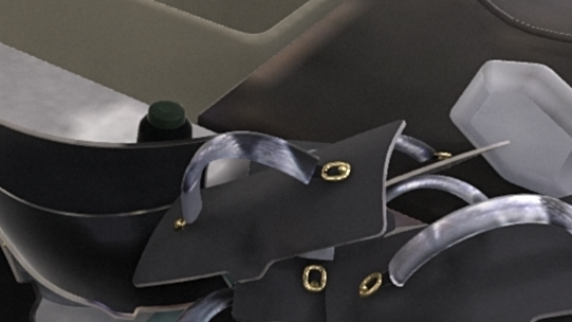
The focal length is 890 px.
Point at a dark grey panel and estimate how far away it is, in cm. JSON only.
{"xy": [354, 166], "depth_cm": 68.9}
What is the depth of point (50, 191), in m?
0.868
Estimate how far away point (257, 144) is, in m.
0.698
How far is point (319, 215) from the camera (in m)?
0.683
